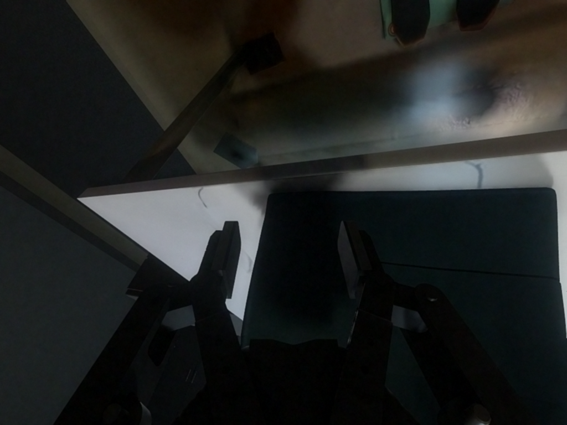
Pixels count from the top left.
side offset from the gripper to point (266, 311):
left 1.9 cm
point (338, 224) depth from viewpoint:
25.9 cm
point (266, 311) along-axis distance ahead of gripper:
1.7 cm
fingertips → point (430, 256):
14.7 cm
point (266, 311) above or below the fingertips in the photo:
below
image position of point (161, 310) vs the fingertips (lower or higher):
lower
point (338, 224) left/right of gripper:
right
